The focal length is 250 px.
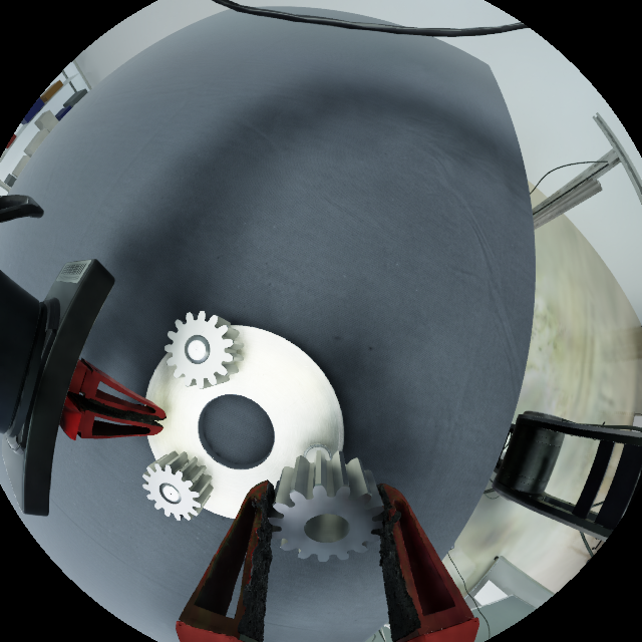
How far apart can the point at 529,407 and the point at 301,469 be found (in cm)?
172.2

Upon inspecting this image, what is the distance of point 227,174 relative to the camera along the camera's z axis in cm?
17.4

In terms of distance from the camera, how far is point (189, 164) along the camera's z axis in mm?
173

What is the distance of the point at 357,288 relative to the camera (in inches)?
6.55

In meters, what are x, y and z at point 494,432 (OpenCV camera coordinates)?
(0.146, 0.094, 0.158)

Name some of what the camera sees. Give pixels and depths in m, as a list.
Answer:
- metal planetary gear (333, 511): 0.064 m

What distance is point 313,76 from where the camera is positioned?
0.209 meters

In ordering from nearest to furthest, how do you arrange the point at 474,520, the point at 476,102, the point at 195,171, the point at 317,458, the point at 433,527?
the point at 317,458 → the point at 433,527 → the point at 195,171 → the point at 476,102 → the point at 474,520

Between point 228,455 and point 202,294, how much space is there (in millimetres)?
112

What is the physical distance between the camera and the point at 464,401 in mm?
160

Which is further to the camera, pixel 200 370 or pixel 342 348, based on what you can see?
pixel 342 348

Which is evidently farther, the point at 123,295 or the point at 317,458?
the point at 123,295

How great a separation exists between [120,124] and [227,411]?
38.9 cm

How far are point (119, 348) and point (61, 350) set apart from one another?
0.376 ft

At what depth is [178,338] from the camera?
0.391 feet

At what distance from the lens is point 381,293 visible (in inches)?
6.59

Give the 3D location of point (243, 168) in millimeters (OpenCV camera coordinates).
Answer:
(-66, -130, 176)

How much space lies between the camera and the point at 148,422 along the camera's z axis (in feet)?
0.362
